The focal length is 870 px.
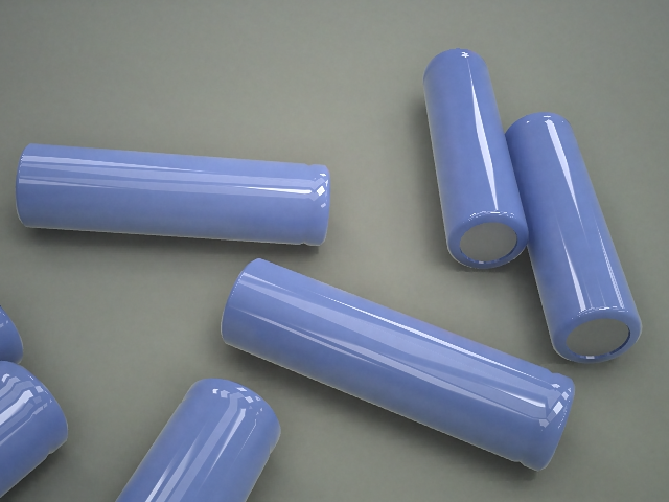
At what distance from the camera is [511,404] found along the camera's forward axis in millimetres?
153

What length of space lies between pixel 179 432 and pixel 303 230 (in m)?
0.061

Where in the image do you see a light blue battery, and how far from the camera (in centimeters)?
(465,104), 21.3 centimeters

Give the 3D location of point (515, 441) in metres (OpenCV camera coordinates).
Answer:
(0.032, 0.033, 0.153)

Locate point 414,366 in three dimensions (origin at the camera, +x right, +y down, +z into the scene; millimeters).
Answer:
(14, 21, 156)

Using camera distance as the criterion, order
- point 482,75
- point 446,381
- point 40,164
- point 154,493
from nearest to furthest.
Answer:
1. point 154,493
2. point 446,381
3. point 40,164
4. point 482,75

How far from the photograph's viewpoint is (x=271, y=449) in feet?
0.491

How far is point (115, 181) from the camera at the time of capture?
181mm

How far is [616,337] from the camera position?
176 millimetres

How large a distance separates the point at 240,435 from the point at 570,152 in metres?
0.108

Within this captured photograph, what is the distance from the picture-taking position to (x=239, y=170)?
185 mm

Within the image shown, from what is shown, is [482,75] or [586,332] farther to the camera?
[482,75]

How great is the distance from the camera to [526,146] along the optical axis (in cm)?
20.8

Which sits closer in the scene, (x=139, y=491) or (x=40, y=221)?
(x=139, y=491)

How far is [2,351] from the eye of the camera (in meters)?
0.154

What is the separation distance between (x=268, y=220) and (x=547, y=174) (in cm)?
6.5

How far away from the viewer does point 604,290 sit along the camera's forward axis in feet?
0.568
